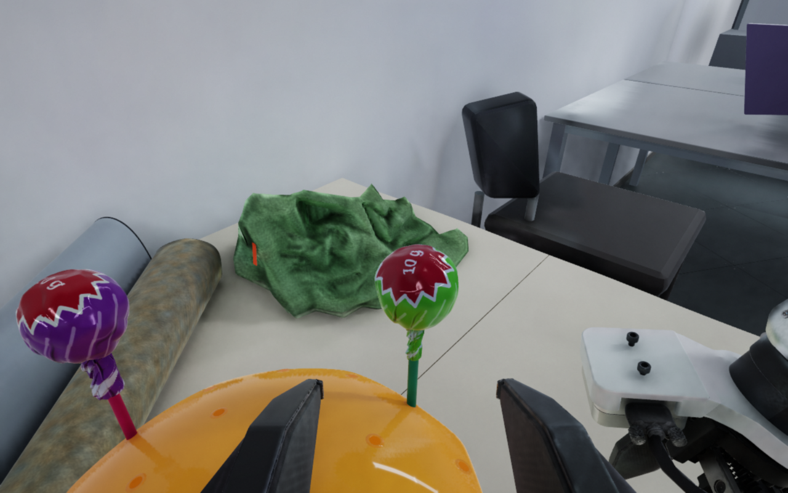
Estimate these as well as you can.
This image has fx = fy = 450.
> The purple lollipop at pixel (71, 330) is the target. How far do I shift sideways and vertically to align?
Left 91 mm, up 3 mm
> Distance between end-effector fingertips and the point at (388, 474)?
47 mm
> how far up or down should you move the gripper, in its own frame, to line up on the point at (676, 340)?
Down 58 mm
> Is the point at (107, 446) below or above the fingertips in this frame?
Below
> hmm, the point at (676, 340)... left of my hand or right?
Right
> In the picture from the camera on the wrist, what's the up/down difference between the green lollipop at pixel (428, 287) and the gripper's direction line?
Up 9 mm
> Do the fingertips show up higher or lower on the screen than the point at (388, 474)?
Higher
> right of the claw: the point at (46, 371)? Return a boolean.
False
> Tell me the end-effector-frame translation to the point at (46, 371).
Left 304 mm, down 173 mm, forward 235 mm
